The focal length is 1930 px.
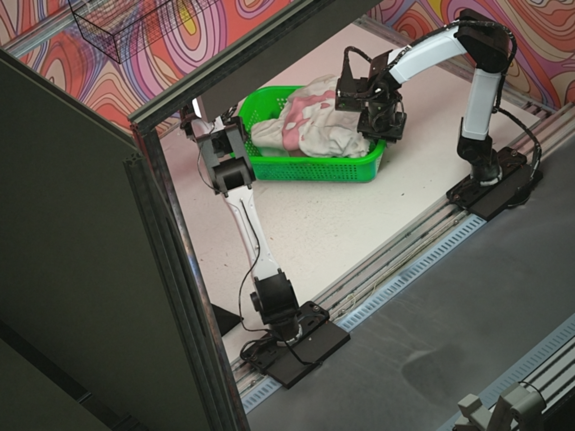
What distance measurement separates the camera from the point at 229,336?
410.2 centimetres

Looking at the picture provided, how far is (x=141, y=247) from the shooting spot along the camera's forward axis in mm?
3380

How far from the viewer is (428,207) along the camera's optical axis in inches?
168.60

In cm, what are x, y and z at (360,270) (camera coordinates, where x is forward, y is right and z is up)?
(418.2, 15.7, -11.9)

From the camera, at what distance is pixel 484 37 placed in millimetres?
3993

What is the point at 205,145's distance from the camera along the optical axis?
397.9 centimetres

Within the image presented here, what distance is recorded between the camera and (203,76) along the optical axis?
3194 mm

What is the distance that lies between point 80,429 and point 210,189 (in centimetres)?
73.8

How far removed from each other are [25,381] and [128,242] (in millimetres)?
813

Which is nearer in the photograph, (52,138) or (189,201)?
(52,138)

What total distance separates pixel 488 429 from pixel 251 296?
26.80 inches

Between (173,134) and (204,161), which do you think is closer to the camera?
(204,161)

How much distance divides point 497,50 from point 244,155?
0.56 metres

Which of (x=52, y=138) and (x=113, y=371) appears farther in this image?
(x=113, y=371)

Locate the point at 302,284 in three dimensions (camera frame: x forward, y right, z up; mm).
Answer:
(4177, 33, -149)

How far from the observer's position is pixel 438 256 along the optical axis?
4.17 meters

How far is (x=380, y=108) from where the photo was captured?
13.624 feet
